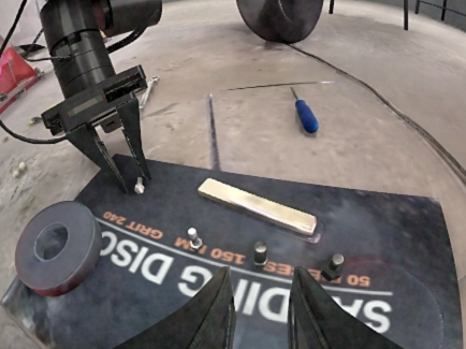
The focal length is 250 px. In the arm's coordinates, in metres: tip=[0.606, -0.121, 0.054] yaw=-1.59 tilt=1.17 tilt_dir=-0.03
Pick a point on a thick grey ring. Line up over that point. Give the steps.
Thick grey ring: at (35, 233)
Where the gripper would land: (259, 320)
Error right in the image: about -0.207 m
Error up in the image: about 0.036 m
Image right, in the arm's axes = (cos(yaw), sin(yaw)) = (cos(-1.59), sin(-1.59)) = (-0.019, -1.000)
Image up, in the arm's axes = (-sin(yaw), cos(yaw)) = (1.000, -0.019)
Move = error right * image right + error up * image up = -0.207 * (-0.019, -1.000) + 0.036 * (1.000, -0.019) = (0.040, 0.206) m
Target = tip + move = (0.606, -0.121) + (0.040, 0.206) = (0.646, 0.085) m
Length of the move = sqrt(0.040^2 + 0.206^2) = 0.210 m
Lined up before moving (within 0.02 m)? 0.210 >= 0.02, so no
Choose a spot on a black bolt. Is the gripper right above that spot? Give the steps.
Black bolt: at (329, 273)
Where the gripper would land: (259, 320)
Error right in the image: about 0.045 m
Error up in the image: about 0.028 m
Image right, in the arm's axes = (cos(yaw), sin(yaw)) = (cos(-1.59), sin(-1.59)) = (-0.019, -1.000)
Image up, in the arm's axes = (-sin(yaw), cos(yaw)) = (1.000, -0.019)
Move = error right * image right + error up * image up = 0.045 * (-0.019, -1.000) + 0.028 * (1.000, -0.019) = (0.027, -0.046) m
Target = tip + move = (0.606, -0.121) + (0.027, -0.046) = (0.633, -0.167) m
Length of the move = sqrt(0.027^2 + (-0.046)^2) = 0.053 m
Lined up (within 0.02 m)? 0.053 >= 0.02, so no
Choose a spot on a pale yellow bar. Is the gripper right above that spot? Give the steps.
Pale yellow bar: at (307, 222)
Where the gripper would land: (259, 320)
Error right in the image: about 0.038 m
Error up in the image: about 0.074 m
Image right, in the arm's axes = (cos(yaw), sin(yaw)) = (cos(-1.59), sin(-1.59)) = (-0.019, -1.000)
Image up, in the arm's axes = (-sin(yaw), cos(yaw)) = (1.000, -0.019)
Move = error right * image right + error up * image up = 0.038 * (-0.019, -1.000) + 0.074 * (1.000, -0.019) = (0.073, -0.039) m
Target = tip + move = (0.606, -0.121) + (0.073, -0.039) = (0.679, -0.160) m
Length of the move = sqrt(0.073^2 + (-0.039)^2) = 0.083 m
Lined up (within 0.02 m)? 0.083 >= 0.02, so no
